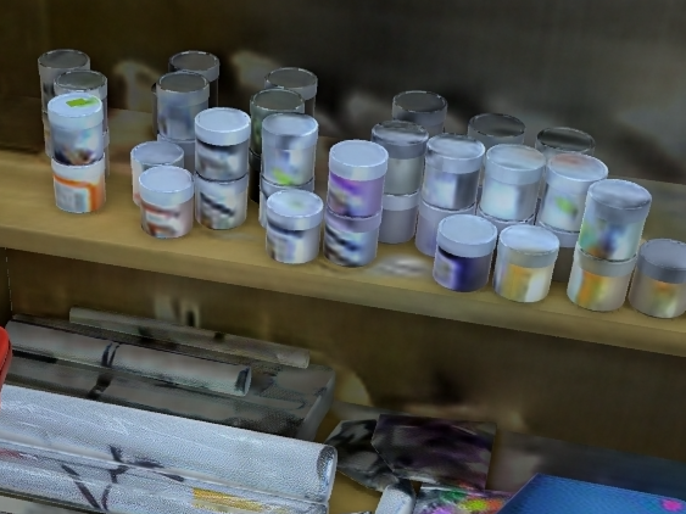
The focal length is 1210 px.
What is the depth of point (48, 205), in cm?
122.1
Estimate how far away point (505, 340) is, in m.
1.448
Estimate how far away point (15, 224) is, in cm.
118.9
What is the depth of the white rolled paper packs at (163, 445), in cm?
138.0
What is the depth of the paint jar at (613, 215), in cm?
107.6
